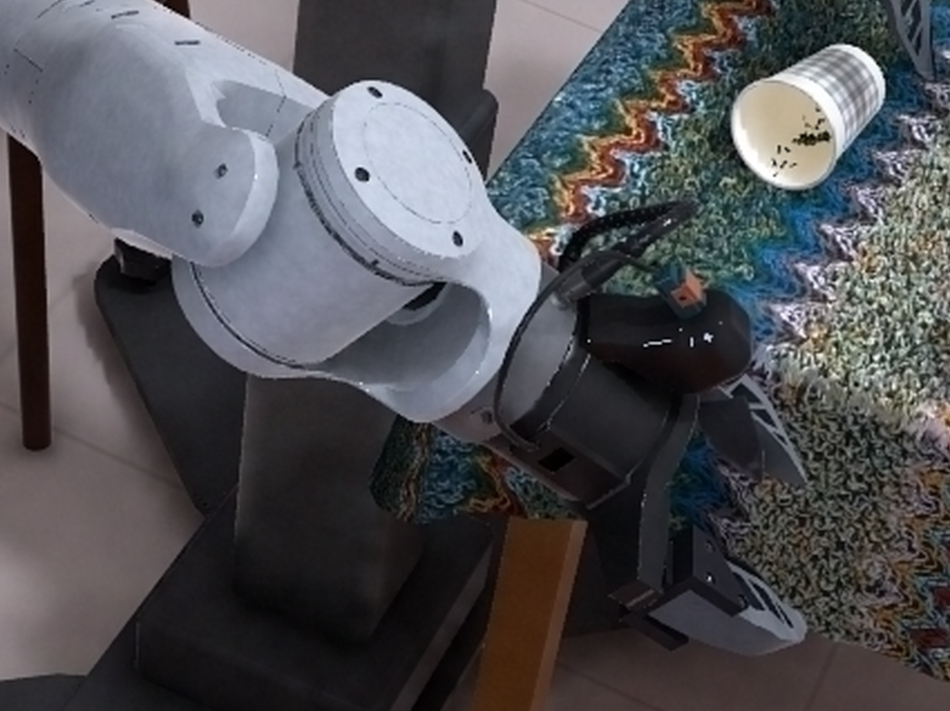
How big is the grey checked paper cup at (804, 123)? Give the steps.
True span ~ 10.4 cm
Edges: (739, 155), (884, 85)
Span in the image = sqrt((884 - 739)**2 + (155 - 85)**2) = 161 px
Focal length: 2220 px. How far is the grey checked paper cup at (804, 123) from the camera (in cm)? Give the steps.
Depth = focal length * true span / span in the image = 2220 * 10.4 / 161 = 143.4 cm
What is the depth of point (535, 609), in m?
1.559
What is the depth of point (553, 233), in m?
1.304
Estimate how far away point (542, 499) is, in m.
1.387
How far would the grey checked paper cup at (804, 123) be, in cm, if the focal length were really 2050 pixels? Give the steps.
Depth = focal length * true span / span in the image = 2050 * 10.4 / 161 = 132.4 cm
